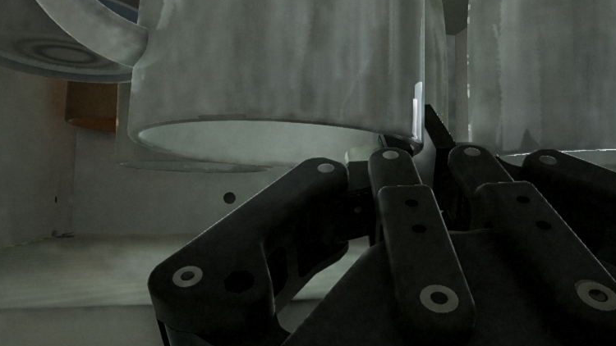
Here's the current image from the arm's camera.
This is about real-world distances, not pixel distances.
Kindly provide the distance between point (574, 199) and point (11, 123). approximately 27.4 centimetres
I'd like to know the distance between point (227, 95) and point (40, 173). approximately 24.9 centimetres
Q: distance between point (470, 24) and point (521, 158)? approximately 7.9 centimetres
